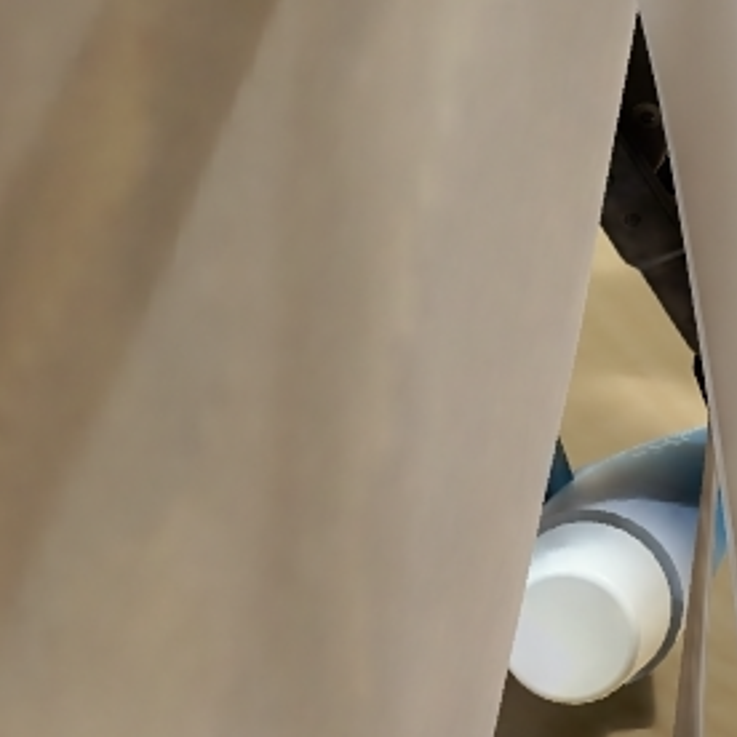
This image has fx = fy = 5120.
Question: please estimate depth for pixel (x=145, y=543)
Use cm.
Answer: 42.2 centimeters

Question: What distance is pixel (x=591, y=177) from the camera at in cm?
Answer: 49.2 centimeters

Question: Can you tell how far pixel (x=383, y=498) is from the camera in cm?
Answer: 45.0 centimeters

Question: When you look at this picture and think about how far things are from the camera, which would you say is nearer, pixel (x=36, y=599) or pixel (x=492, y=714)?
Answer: Pixel (x=36, y=599)

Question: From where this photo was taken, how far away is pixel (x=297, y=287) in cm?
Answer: 42.8 centimeters

